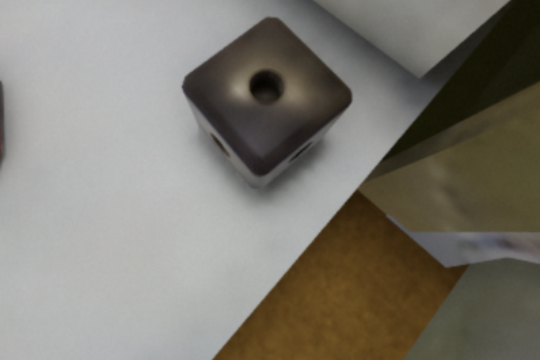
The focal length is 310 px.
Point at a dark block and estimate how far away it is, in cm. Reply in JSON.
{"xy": [288, 103], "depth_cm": 7.9}
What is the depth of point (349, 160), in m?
0.110
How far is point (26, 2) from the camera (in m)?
0.130
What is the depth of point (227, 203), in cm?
10.7
